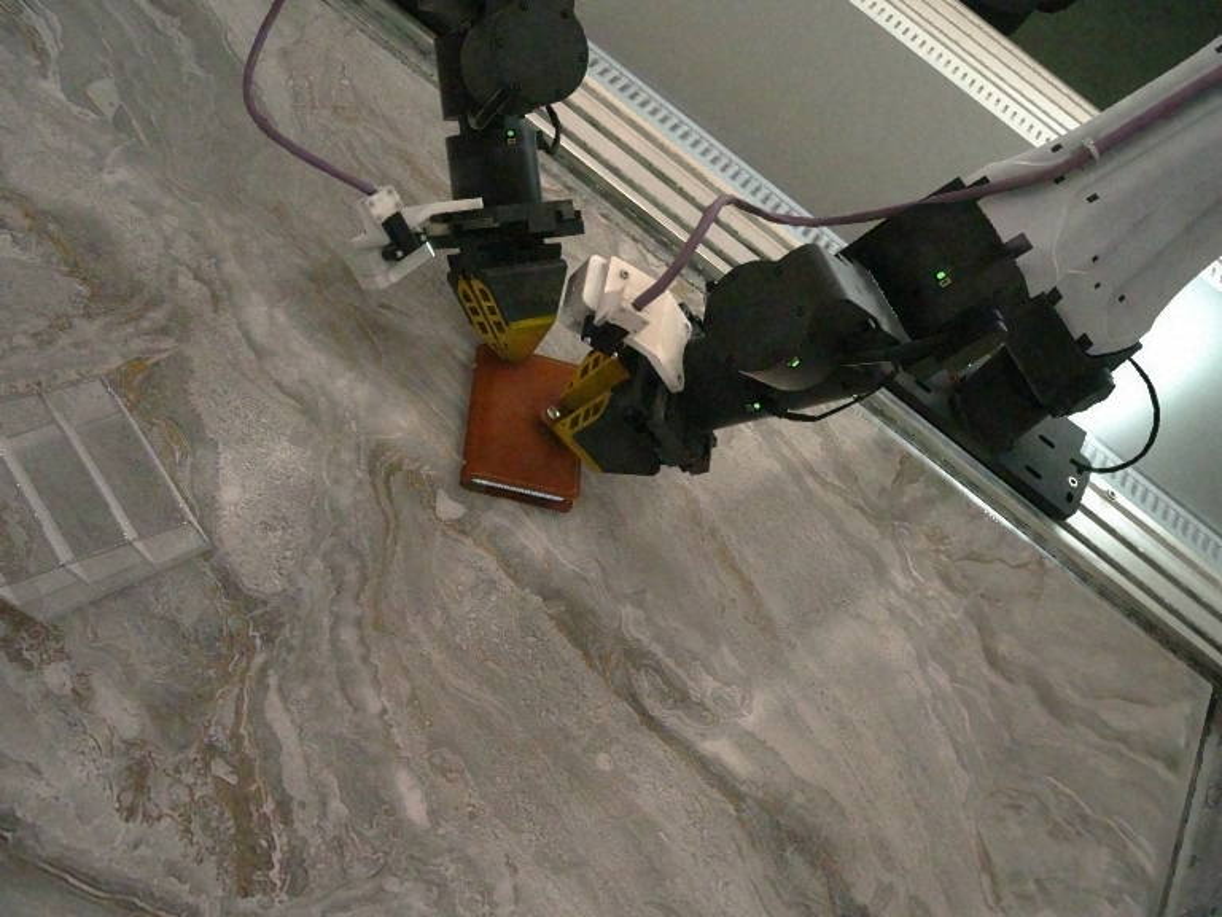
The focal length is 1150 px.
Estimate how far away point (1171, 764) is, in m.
0.828
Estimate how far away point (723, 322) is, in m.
0.580
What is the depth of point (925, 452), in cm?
92.3
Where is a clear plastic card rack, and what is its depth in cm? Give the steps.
Position in the image: (96, 473)
Edges: (26, 393), (114, 592)
Span in pixels = sqrt((114 - 26)**2 + (592 - 393)**2) = 218 px
Actual span ~ 11.0 cm
Depth = focal length * actual span / span in pixels = 1150 * 11.0 / 218 = 58.0 cm
